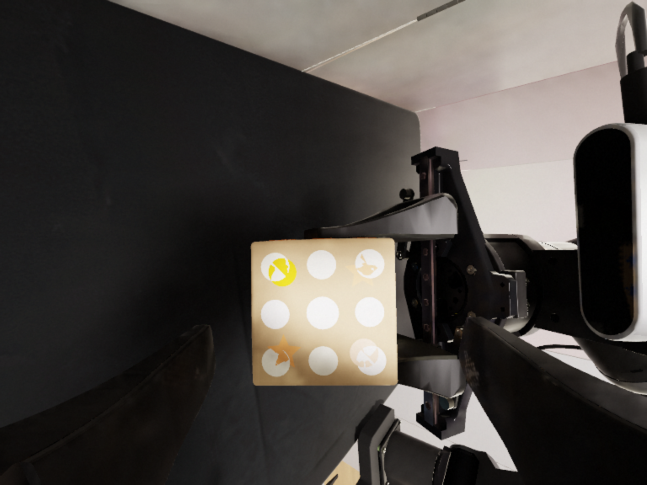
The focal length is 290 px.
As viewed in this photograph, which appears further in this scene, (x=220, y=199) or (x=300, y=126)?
(x=300, y=126)

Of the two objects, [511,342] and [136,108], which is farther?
[136,108]

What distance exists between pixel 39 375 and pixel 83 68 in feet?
0.704

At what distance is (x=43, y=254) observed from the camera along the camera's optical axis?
0.194 metres

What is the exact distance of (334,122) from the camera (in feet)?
1.426

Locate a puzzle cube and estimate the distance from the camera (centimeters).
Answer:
[328, 337], 11.0 centimeters

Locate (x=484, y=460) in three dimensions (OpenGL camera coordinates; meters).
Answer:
(0.250, -0.337, -0.448)

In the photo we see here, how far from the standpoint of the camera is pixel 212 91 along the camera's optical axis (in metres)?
0.282

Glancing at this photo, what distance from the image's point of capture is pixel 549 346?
30.8 cm

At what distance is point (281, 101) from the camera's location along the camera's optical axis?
352mm

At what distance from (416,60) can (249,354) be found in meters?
0.428

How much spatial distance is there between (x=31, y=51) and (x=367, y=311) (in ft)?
0.866

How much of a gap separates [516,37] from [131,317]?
1.676ft

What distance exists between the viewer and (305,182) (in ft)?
1.279

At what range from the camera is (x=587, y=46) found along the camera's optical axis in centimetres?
40.5

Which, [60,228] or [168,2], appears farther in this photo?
[168,2]

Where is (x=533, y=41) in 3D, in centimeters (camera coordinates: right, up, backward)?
(26.7, 25.6, -36.8)

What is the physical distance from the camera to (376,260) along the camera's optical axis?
109 millimetres
